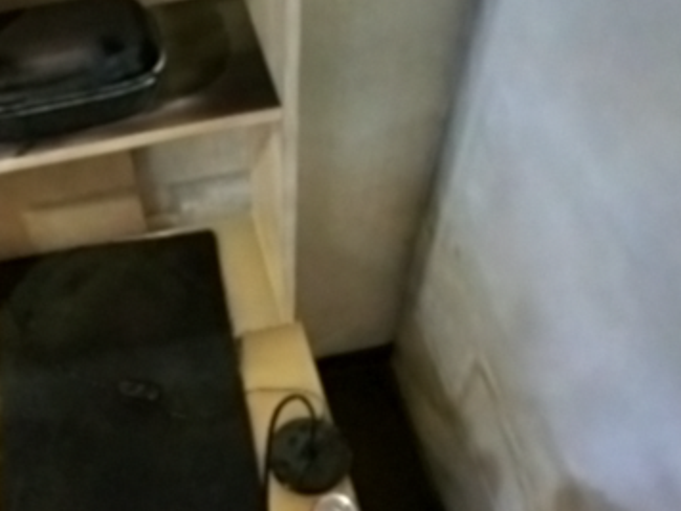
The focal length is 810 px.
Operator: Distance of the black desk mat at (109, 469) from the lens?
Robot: 1163 millimeters
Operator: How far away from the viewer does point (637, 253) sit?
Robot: 1006 millimeters
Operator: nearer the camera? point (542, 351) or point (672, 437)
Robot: Point (672, 437)
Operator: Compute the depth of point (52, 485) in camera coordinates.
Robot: 1141 millimeters
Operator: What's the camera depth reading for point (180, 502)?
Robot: 1145 millimeters
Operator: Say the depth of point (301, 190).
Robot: 1518 millimeters
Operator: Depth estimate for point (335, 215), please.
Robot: 1608 millimeters
